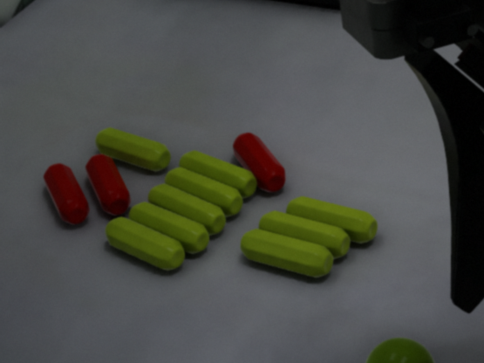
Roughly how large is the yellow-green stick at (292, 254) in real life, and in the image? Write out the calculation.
Actual size ≈ 5.3 cm
Endpoints: (240, 240), (332, 265)
Apparent size = √((332 − 240)² + (265 − 240)²) = 95 px
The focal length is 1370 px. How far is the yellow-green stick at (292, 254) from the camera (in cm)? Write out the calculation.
Depth = focal length × actual size ÷ apparent size = 1370 × 5.3 ÷ 95 = 76.4 cm
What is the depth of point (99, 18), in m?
0.99
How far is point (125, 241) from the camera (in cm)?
75.2
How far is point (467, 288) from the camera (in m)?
0.60
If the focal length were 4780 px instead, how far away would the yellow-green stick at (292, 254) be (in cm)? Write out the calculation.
Depth = focal length × actual size ÷ apparent size = 4780 × 5.3 ÷ 95 = 266.7 cm
